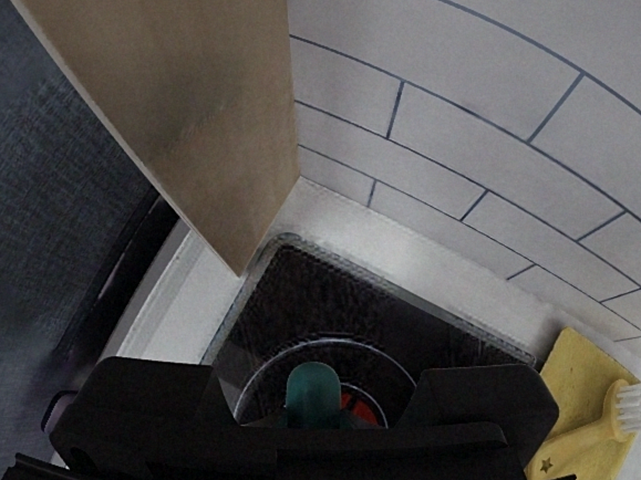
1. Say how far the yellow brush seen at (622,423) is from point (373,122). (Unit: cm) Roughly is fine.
23
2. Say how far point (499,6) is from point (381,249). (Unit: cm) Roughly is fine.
16
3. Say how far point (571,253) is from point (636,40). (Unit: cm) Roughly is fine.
12
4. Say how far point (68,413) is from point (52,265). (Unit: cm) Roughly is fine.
23
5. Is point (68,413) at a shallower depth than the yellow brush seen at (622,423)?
Yes.
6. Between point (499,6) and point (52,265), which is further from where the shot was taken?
point (52,265)
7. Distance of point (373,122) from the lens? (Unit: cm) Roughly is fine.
15
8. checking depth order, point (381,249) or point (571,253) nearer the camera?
point (571,253)
